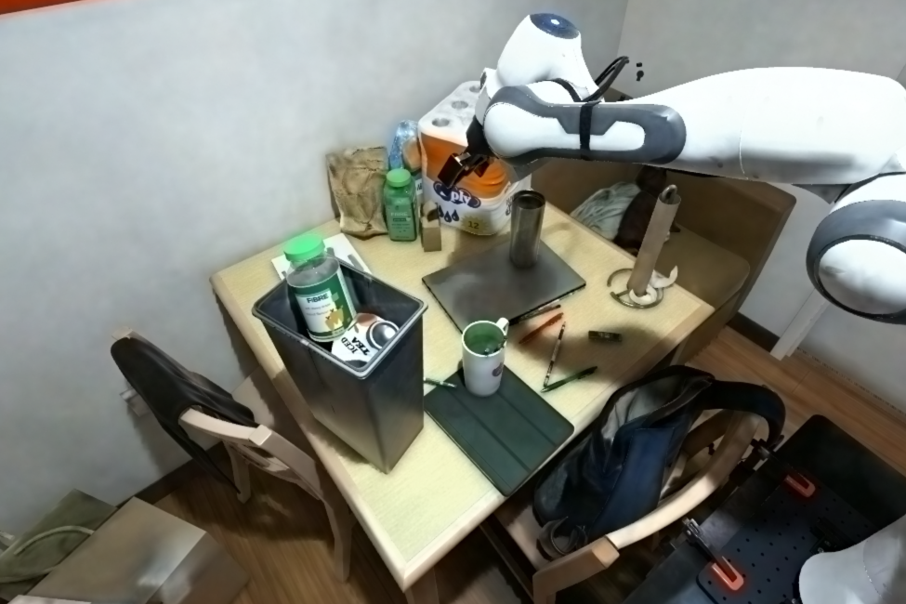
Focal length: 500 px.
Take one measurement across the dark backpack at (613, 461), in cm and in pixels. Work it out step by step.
Physical size ~ 50.8 cm
Edges: (534, 503), (759, 385)
Size in the image = sqrt((759 - 534)**2 + (503 - 385)**2) = 254 px
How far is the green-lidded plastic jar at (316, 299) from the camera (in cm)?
74.5
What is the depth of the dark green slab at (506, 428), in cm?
99.6
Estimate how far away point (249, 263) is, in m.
1.325
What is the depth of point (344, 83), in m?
1.248
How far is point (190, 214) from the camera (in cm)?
117.1
